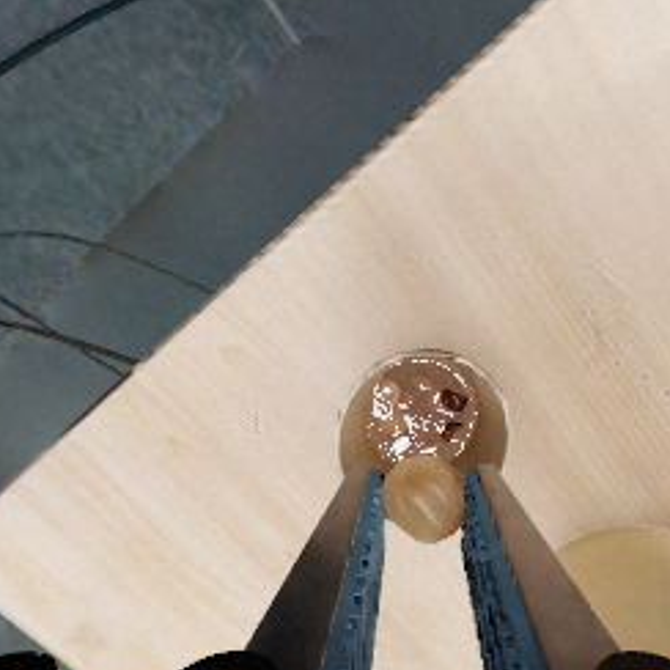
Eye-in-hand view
The range offset of pixel (x=506, y=531) beyond pixel (x=605, y=652) is 2.7 centimeters.
The depth at pixel (x=616, y=632) is 14.3 centimeters.
The Euclidean distance from pixel (x=605, y=652) to pixel (x=506, y=531) measures 2.7 centimeters.
From the lens, pixel (x=492, y=448) is about 16.5 centimeters away.
The distance from the camera to pixel (x=564, y=630) comes out to 3.8 centimeters.
